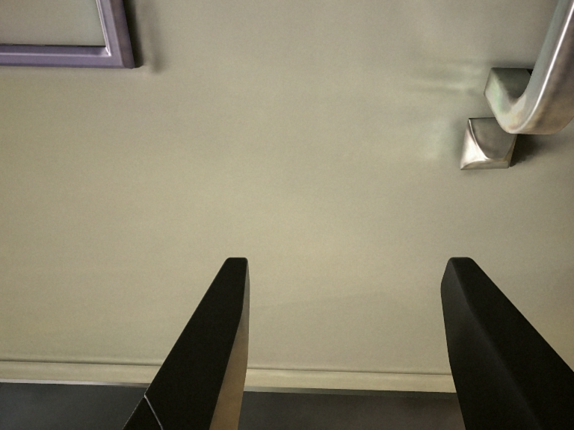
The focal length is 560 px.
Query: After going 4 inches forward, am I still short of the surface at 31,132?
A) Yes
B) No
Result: B
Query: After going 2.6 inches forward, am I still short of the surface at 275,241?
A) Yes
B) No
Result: B
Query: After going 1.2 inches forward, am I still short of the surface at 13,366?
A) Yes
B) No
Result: A
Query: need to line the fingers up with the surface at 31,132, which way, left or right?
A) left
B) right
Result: A
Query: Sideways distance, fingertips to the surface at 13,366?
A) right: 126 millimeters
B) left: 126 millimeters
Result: B
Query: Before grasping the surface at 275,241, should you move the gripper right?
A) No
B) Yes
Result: A
